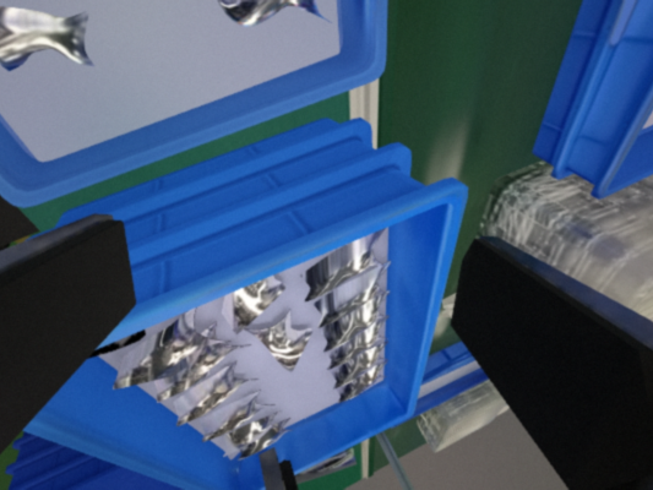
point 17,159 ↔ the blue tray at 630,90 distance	72.9 cm
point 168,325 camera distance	31.8 cm
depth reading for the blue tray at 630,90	45.4 cm
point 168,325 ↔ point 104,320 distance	29.0 cm
